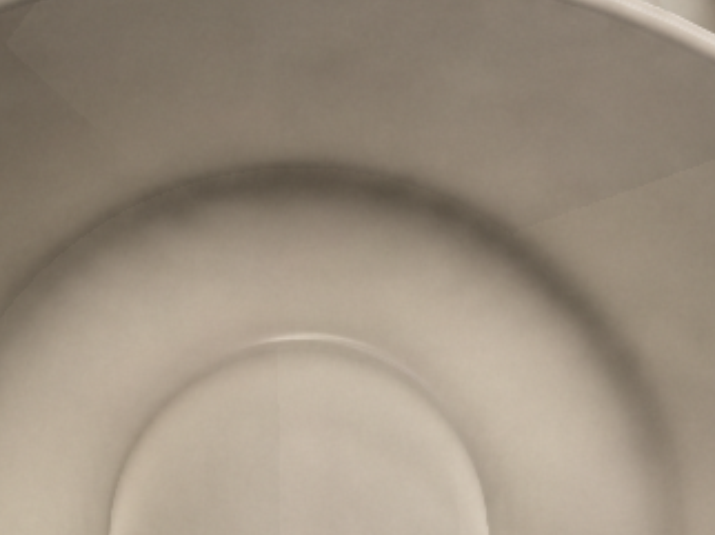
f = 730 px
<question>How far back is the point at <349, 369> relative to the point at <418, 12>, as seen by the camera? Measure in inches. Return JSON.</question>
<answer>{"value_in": 2.2}</answer>
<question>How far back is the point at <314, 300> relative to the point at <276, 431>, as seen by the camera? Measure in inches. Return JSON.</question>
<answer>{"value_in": 1.1}</answer>
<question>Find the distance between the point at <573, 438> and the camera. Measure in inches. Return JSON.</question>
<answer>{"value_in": 5.7}</answer>
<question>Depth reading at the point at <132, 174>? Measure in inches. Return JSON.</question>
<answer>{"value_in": 4.7}</answer>
